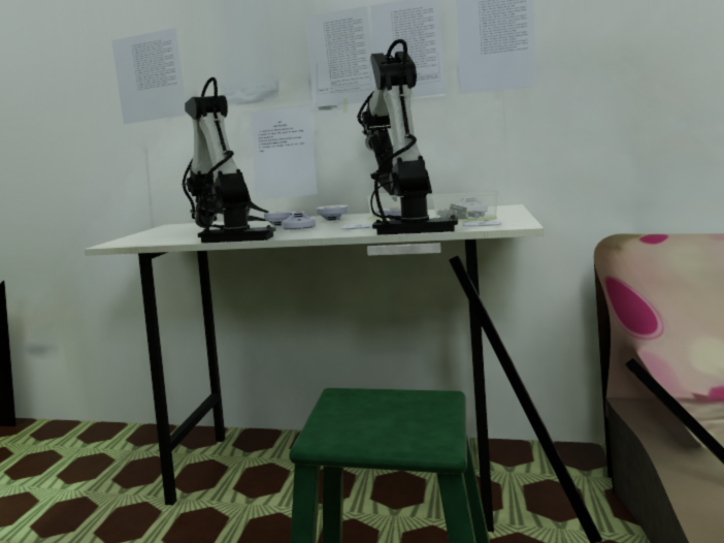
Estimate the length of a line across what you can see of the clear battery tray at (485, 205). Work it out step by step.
Actual size: about 15.4 cm
Edge pixels: (434, 207), (496, 204)
Size in pixels = sqrt((496 - 434)^2 + (207 - 204)^2) = 62 px
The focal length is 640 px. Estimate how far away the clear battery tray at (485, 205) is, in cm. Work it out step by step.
Distance = focal length * actual size / size in pixels = 640 * 15.4 / 62 = 159.0 cm
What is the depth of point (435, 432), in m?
1.130
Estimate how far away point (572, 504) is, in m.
1.287
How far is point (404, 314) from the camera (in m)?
2.068
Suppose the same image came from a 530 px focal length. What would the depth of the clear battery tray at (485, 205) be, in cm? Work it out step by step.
Distance = focal length * actual size / size in pixels = 530 * 15.4 / 62 = 131.6 cm
